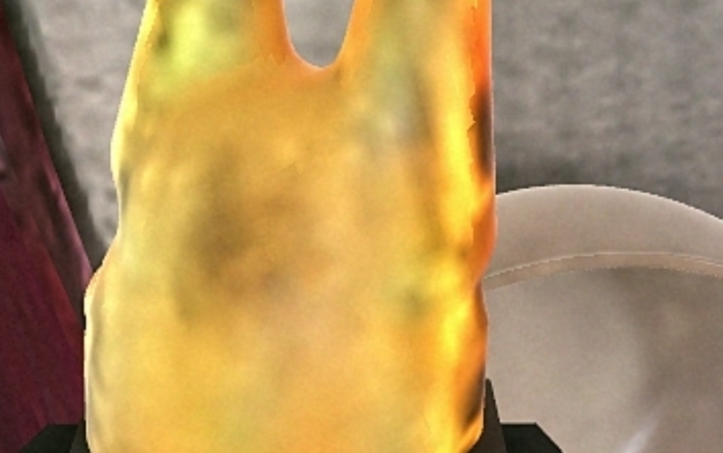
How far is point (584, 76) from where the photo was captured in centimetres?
23.6

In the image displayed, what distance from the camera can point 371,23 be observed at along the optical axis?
0.347ft

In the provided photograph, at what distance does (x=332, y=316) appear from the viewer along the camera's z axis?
10.8 cm

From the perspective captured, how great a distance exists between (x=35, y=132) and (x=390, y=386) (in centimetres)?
14.2

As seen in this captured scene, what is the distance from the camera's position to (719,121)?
0.792 feet

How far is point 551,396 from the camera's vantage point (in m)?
0.26

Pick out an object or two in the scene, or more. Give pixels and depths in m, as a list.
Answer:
- yellow rubber chicken (347,265): 0.108 m

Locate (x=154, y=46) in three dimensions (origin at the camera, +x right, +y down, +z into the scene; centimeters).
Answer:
(-2.0, -1.8, 11.7)

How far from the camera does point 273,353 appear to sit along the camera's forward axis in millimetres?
107

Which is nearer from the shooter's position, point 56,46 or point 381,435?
point 381,435

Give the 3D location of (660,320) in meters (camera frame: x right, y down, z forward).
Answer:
(0.063, 0.020, 0.255)

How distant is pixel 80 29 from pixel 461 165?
138 millimetres

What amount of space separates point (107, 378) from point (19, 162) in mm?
117

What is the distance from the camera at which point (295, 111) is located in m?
0.11

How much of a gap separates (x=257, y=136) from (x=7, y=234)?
13.3 cm

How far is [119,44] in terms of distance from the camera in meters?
0.23
